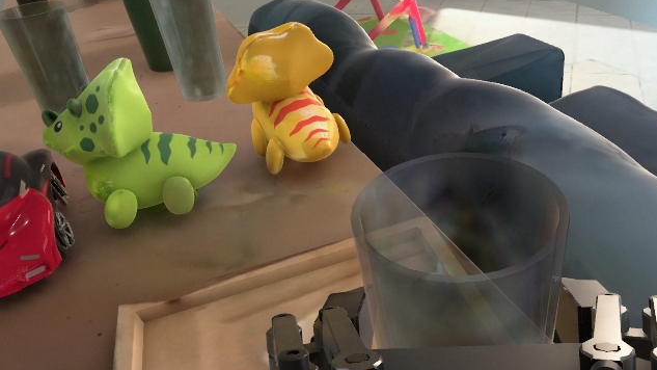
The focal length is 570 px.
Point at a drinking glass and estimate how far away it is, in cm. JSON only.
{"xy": [480, 221], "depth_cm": 22.5}
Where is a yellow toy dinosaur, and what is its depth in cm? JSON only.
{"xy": [281, 114], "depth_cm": 53.8}
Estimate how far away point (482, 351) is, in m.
0.136
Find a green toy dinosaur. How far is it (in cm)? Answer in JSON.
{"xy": [126, 169], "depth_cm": 48.0}
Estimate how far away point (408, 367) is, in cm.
13.0
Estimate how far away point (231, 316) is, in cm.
38.6
